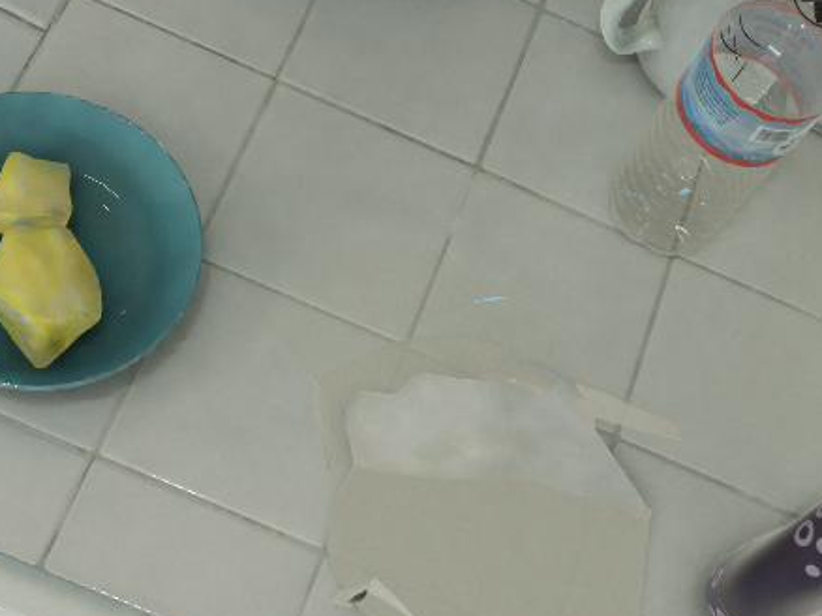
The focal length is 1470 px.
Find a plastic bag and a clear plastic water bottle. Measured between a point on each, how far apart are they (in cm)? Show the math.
Plastic bag: pixel (517, 513), depth ≈ 68.8 cm
Clear plastic water bottle: pixel (661, 175), depth ≈ 70.3 cm
Gap across the image ≈ 17.5 cm
Depth gap = 70.3 - 68.8 = 1.5 cm
Total distance = √(gap across the image² + depth gap²) = √(17.5² + 1.5²) = 17.6 cm
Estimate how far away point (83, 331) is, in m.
0.651
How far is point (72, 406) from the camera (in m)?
0.663
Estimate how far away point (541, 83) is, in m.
0.785
